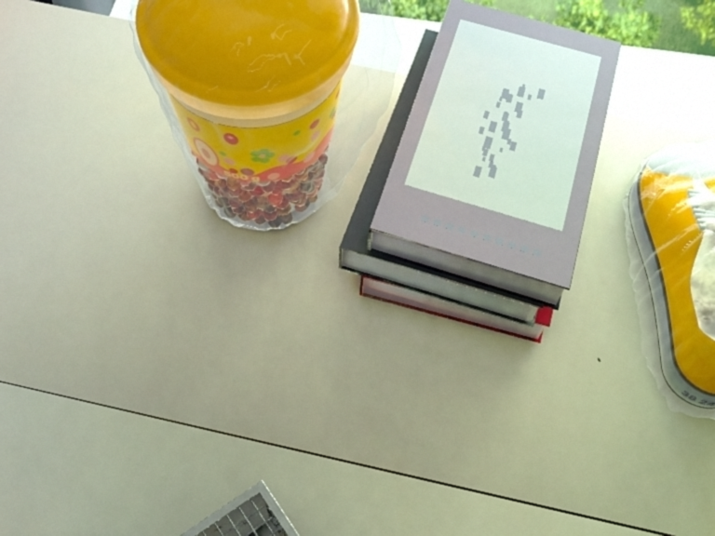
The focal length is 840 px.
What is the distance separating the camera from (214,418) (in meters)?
0.68

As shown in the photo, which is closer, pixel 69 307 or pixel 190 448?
pixel 190 448

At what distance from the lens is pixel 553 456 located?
675mm

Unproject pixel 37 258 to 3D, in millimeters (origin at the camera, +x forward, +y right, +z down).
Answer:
(745, -284, -9)

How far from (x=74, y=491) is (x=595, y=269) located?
0.48 metres

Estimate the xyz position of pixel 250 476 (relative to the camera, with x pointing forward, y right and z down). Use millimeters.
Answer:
(658, -83, 164)

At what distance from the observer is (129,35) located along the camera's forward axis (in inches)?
34.52

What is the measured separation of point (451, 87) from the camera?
72.0cm

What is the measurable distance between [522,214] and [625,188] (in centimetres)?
19.6

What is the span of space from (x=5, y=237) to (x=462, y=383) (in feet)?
1.40

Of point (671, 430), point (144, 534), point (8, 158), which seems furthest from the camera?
point (8, 158)

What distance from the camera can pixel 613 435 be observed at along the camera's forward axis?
686mm

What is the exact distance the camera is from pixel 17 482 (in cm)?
64.9

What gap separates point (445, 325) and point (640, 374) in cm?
17.0

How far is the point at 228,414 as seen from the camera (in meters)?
0.68

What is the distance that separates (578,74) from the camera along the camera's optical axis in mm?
731

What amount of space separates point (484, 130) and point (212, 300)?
27.4 cm

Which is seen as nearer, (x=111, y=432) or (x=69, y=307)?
(x=111, y=432)

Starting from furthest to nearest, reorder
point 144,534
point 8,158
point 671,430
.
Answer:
point 8,158 > point 671,430 > point 144,534

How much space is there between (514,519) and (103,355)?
359 mm

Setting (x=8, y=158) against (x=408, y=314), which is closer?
(x=408, y=314)

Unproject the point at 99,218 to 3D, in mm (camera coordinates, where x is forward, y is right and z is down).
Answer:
(768, -236, -45)

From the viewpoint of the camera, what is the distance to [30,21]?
0.88 m
